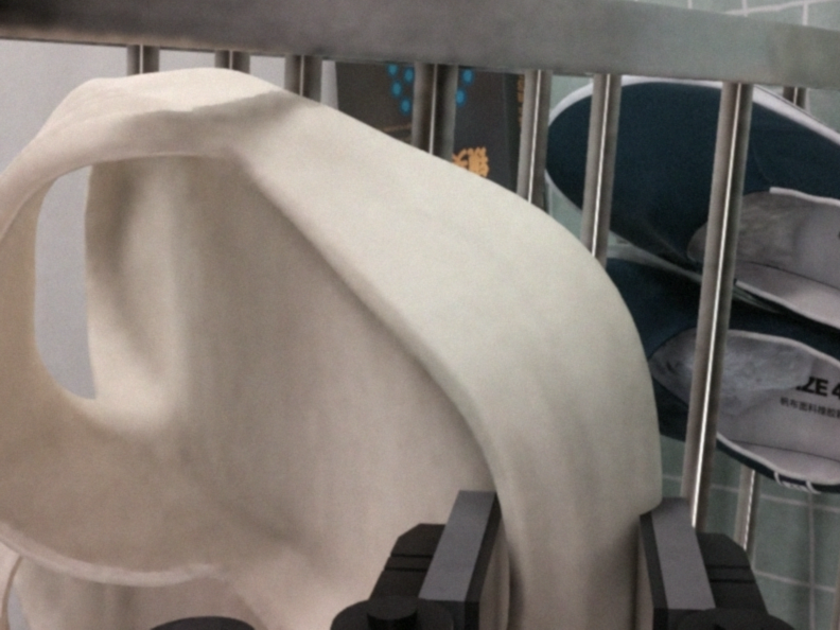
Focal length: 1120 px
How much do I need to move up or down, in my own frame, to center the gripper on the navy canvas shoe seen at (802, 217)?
7mm up
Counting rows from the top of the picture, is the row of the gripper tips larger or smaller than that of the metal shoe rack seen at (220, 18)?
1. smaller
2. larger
2
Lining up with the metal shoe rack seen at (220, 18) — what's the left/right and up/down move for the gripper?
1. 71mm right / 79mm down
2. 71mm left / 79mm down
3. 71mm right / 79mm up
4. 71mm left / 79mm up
4
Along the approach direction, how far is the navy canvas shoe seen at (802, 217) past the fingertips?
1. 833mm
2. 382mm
2
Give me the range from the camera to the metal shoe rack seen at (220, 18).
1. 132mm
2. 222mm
2
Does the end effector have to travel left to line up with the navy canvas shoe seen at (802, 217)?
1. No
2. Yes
1
